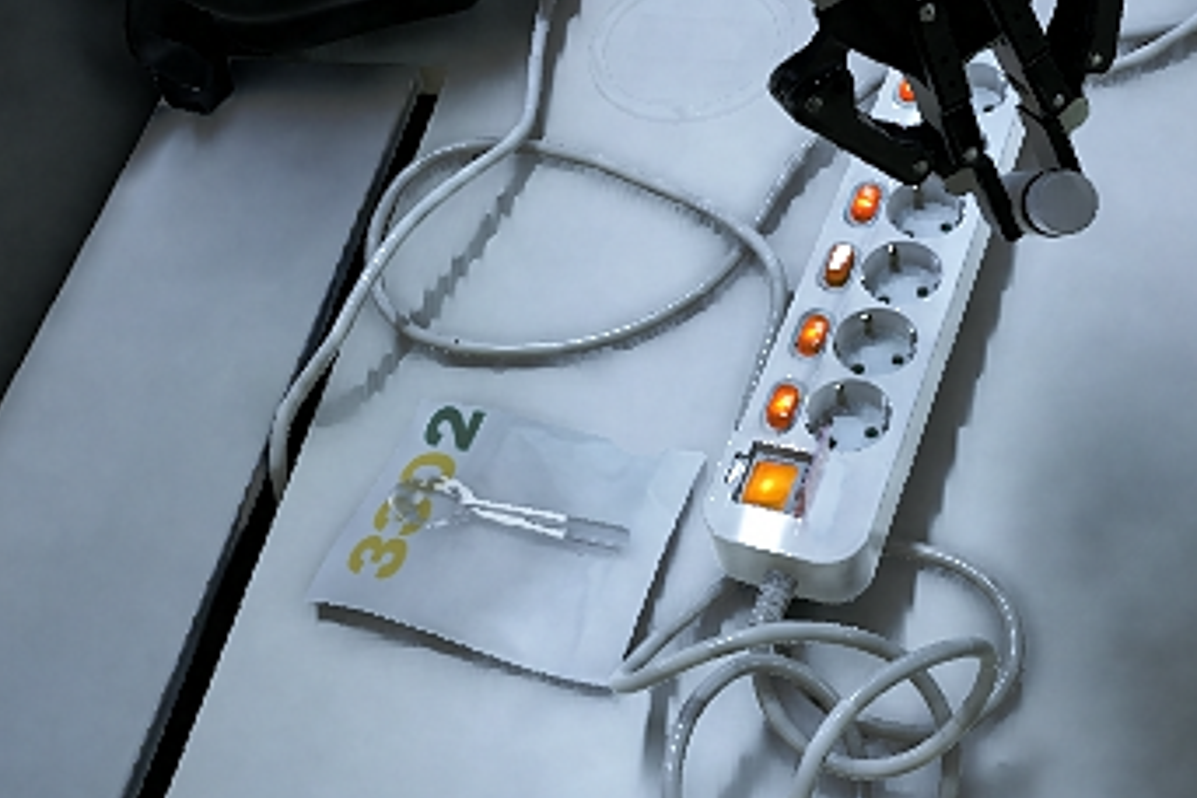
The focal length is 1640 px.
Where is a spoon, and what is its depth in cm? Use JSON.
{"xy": [575, 526], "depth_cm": 74.6}
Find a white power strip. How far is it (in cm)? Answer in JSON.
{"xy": [845, 463], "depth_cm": 70.5}
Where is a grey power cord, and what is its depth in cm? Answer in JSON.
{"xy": [820, 747], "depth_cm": 58.2}
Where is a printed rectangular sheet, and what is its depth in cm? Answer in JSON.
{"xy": [540, 624], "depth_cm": 72.6}
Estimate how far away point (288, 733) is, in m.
0.720
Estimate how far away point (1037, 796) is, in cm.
66.1
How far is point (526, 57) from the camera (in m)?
0.950
